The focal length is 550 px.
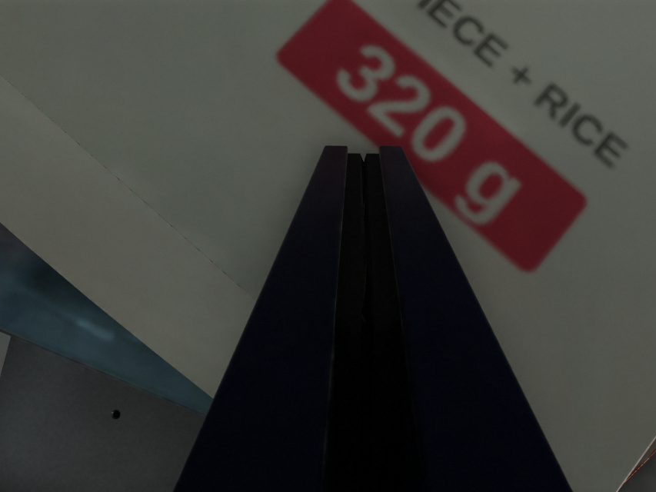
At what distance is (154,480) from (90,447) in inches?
3.90

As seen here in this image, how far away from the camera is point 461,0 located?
0.105 metres

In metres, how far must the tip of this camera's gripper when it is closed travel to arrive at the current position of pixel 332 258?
0.043

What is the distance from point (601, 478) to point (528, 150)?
6.0 centimetres

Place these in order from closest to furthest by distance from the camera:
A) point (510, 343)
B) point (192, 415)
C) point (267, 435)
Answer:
point (267, 435), point (510, 343), point (192, 415)

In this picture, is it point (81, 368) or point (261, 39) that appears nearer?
point (261, 39)

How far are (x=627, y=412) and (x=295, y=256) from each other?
79 mm

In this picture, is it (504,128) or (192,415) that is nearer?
(504,128)

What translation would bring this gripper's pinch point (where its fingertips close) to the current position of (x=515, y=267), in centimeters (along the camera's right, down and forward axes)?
(2.8, 0.7, 0.6)

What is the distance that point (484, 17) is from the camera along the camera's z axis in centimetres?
10.5

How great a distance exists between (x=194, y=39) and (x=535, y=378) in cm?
8.7

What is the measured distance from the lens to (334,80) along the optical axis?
0.332 ft

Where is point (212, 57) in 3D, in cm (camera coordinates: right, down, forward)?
(-2.1, -3.5, 10.1)

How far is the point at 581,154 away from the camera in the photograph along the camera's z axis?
0.101 meters

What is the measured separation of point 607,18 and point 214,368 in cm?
10.1

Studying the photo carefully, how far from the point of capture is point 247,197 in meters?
0.098

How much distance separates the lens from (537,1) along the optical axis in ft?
0.347

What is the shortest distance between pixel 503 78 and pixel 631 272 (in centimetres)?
4.3

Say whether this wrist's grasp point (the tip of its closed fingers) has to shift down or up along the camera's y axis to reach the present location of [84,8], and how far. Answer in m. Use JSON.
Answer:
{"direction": "up", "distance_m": 0.040}

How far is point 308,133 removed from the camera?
0.100 m

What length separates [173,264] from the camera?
97 mm

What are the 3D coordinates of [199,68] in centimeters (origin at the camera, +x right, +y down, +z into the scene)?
(-2.4, -3.3, 10.1)

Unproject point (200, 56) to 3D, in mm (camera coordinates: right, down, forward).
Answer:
(-23, -35, 101)

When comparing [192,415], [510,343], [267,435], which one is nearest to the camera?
[267,435]

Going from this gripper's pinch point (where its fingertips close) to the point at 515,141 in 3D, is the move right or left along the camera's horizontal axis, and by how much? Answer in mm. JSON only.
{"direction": "right", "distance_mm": 29}

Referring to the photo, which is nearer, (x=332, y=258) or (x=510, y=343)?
(x=332, y=258)

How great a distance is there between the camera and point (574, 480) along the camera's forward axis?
9.4 cm
